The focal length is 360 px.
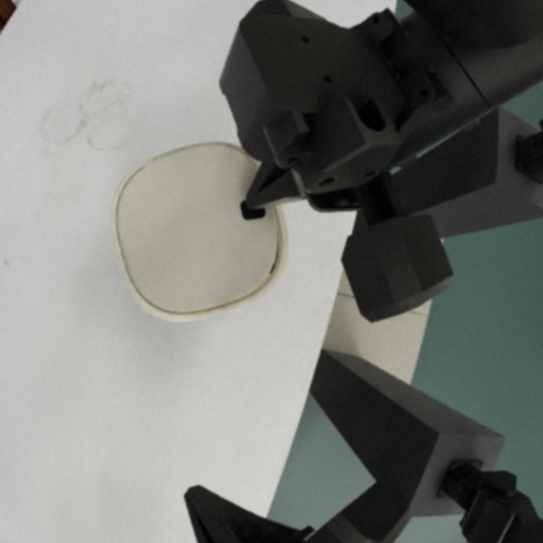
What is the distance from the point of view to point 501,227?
126.8 centimetres

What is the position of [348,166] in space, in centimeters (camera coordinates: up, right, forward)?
(3.1, 2.3, 10.1)

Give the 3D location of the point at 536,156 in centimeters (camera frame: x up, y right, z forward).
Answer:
(16.4, 38.6, 40.2)

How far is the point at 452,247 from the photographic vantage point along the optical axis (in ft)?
4.05

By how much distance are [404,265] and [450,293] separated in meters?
1.26

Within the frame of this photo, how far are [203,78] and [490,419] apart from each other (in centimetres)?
158.9

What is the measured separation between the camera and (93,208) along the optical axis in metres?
0.37

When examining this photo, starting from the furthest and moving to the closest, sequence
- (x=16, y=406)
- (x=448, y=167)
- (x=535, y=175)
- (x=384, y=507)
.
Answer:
(x=448, y=167)
(x=535, y=175)
(x=16, y=406)
(x=384, y=507)

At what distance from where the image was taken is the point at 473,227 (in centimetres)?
65.4

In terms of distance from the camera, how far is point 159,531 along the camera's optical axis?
37.0 centimetres

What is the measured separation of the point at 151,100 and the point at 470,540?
655 millimetres

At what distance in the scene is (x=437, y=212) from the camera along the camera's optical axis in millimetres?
644

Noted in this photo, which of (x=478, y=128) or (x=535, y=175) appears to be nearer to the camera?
(x=535, y=175)

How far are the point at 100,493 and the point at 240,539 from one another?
1.028ft

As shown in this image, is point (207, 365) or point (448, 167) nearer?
point (207, 365)

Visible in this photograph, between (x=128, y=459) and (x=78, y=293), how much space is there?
208mm

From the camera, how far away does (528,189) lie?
44.5 cm

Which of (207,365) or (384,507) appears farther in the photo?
(207,365)

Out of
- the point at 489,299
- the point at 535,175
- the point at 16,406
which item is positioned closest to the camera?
the point at 16,406

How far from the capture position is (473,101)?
0.12m

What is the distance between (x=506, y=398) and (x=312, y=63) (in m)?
1.65

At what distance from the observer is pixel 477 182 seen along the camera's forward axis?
1.586 feet

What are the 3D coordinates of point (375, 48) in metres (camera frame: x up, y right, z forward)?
(0.090, 0.042, 0.121)
